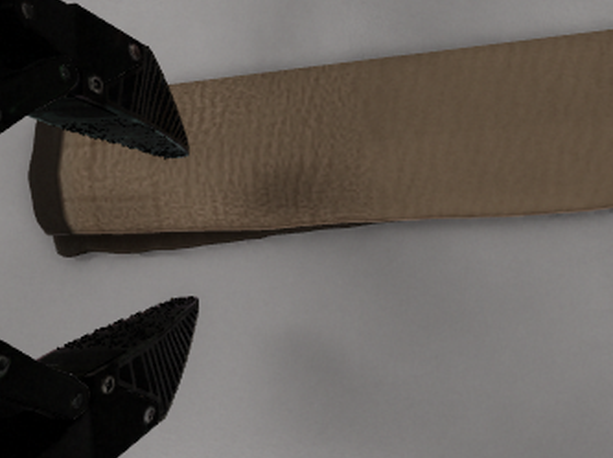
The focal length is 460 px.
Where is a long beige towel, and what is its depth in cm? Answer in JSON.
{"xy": [415, 151], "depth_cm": 21.6}
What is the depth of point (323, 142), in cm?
22.2
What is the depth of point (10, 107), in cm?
9.5
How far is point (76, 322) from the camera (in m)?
0.253
